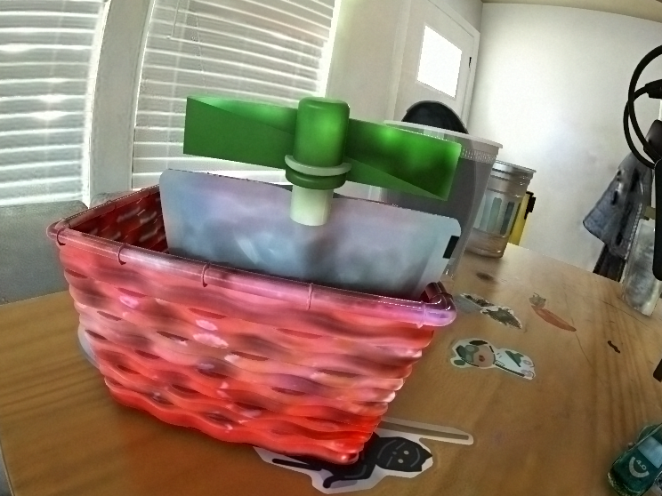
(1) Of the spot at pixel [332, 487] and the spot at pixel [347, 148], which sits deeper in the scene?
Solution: spot at pixel [332, 487]
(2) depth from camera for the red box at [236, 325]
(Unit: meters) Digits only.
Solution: 0.091
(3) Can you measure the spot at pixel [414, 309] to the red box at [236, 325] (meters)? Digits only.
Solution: 0.048
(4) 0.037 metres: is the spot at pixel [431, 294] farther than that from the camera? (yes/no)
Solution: yes
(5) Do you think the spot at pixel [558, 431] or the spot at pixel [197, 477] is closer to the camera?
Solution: spot at pixel [197, 477]
